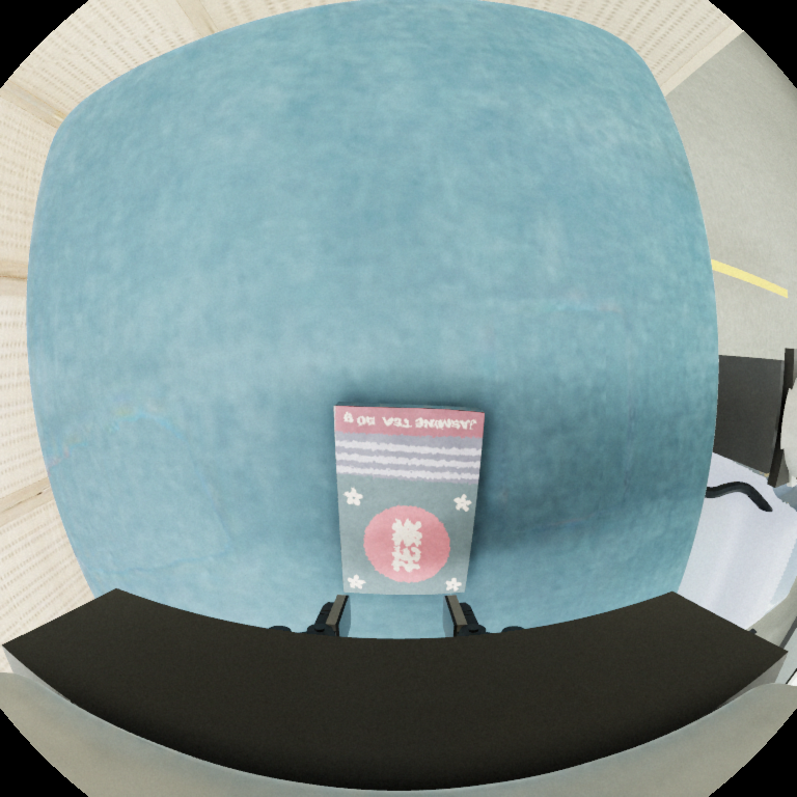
lateral correction for the spot at x=520, y=514: right
fingertip-to-tea box at pixel x=400, y=506 distance: 7.3 cm
gripper lateral delta to the spot at x=228, y=378: 12.2 cm left
the spot at x=520, y=514 range from camera: 24.6 cm
the spot at x=108, y=225 up/down from approach axis (gripper frame): 28.0 cm up
the spot at x=228, y=378 height off gripper centerline, wrist view: 14.1 cm up
distance camera to the spot at x=228, y=378: 23.1 cm
left or right from the jaws to the spot at x=108, y=225: left
